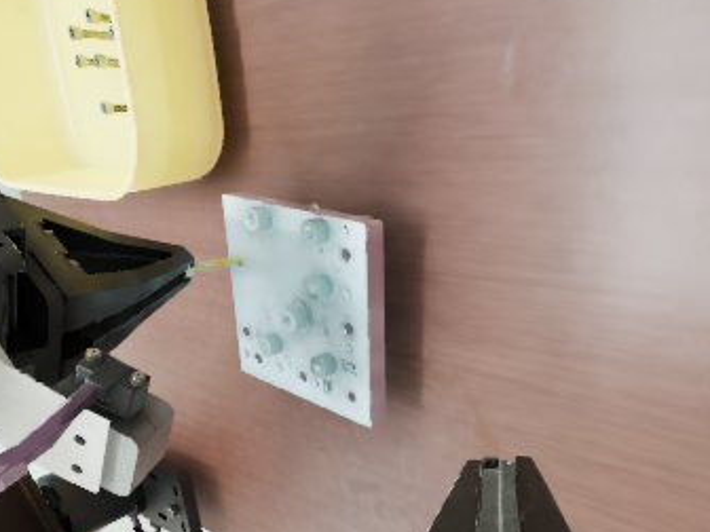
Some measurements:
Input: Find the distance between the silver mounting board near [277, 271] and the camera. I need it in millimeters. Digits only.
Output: 341
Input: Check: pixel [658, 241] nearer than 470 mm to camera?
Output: Yes.
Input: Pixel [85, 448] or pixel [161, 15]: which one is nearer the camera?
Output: pixel [85, 448]
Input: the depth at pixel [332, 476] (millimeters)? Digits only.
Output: 408
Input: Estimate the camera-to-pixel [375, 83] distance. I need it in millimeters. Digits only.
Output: 311
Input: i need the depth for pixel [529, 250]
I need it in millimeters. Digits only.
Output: 260
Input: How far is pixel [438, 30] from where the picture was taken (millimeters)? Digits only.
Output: 277
